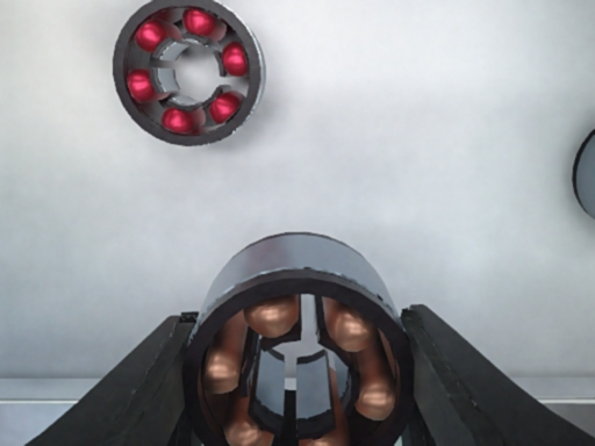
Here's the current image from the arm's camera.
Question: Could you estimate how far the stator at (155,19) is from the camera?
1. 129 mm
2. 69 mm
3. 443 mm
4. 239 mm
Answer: 1. 129 mm

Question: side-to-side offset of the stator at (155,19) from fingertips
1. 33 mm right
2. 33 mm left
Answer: 2. 33 mm left

